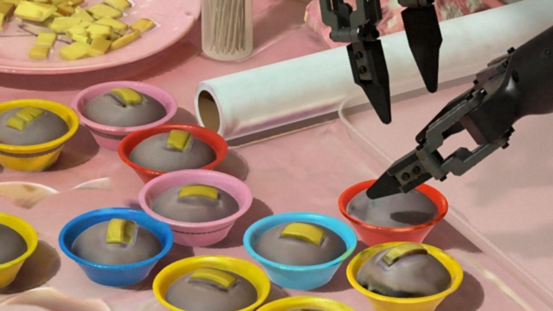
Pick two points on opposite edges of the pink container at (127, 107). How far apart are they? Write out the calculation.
Physical size ≈ 7.9 cm
Edge pixels: (70, 107), (177, 107)
Size in the image = 177 − 70 = 107 px
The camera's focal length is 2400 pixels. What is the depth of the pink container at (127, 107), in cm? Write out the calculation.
Depth = focal length × physical size ÷ size in the image = 2400 × 7.9 ÷ 107 = 177.2 cm
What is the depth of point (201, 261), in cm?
160.1
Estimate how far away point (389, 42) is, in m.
1.839
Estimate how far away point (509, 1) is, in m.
2.716
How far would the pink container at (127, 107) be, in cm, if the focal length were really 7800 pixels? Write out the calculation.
Depth = focal length × physical size ÷ size in the image = 7800 × 7.9 ÷ 107 = 575.9 cm
